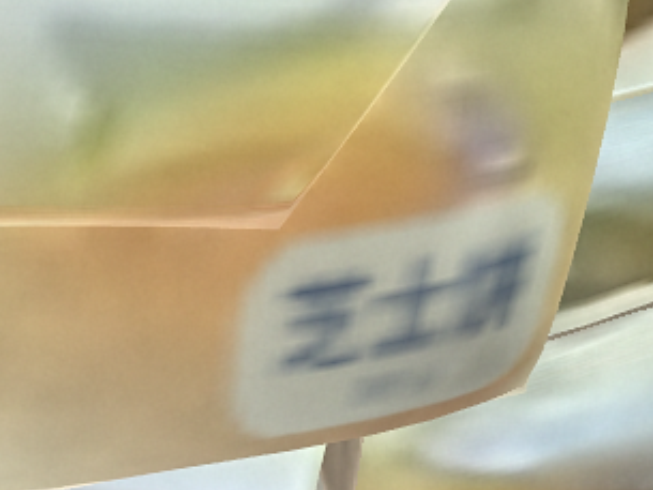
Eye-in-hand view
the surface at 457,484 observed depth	0.24 m
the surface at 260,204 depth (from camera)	0.15 m
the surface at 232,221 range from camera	0.15 m
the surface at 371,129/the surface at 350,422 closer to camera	the surface at 371,129
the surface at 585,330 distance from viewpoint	0.23 m
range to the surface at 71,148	0.14 m
